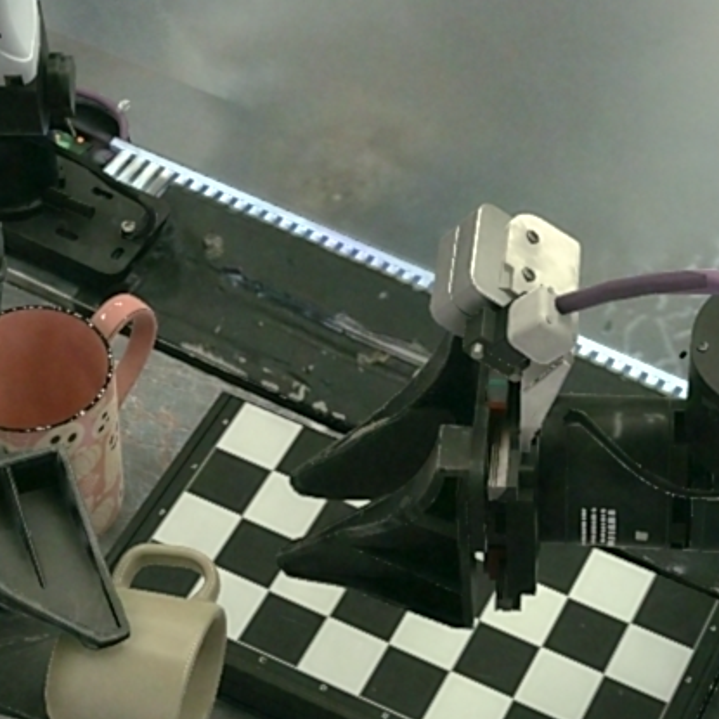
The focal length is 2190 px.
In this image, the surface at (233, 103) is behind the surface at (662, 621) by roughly 29.1 cm.
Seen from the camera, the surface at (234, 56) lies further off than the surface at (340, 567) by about 61.7 cm.
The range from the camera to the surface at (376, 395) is 128.9 cm.
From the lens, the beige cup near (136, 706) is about 77.9 cm away.
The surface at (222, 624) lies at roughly 82.5 cm from the camera.
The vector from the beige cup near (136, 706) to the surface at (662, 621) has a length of 44.4 cm.
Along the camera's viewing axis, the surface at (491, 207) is 76.7 cm out.
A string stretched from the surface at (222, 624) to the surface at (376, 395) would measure 47.5 cm.
